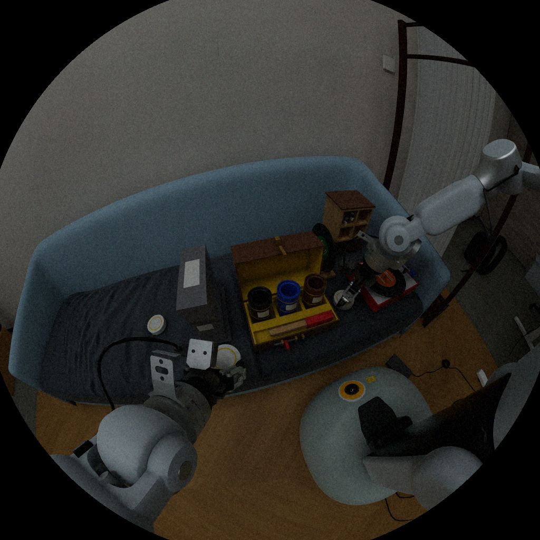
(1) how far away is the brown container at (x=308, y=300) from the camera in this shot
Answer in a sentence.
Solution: Looking through the camera, the brown container at (x=308, y=300) is about 557 millimetres away.
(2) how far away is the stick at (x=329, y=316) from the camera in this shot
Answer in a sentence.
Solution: Looking through the camera, the stick at (x=329, y=316) is about 527 millimetres away.
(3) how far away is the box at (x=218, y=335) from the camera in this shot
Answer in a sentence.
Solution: Looking through the camera, the box at (x=218, y=335) is about 508 millimetres away.
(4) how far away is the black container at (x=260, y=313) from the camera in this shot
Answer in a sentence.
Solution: Looking through the camera, the black container at (x=260, y=313) is about 513 millimetres away.
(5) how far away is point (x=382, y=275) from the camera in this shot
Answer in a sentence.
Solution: Looking through the camera, point (x=382, y=275) is about 630 millimetres away.
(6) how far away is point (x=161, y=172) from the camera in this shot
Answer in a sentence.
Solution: Looking through the camera, point (x=161, y=172) is about 698 millimetres away.
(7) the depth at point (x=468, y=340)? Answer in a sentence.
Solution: The distance between the camera and point (x=468, y=340) comes out to 776 millimetres.
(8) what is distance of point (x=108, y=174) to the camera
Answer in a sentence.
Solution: From the lens, point (x=108, y=174) is about 601 millimetres away.
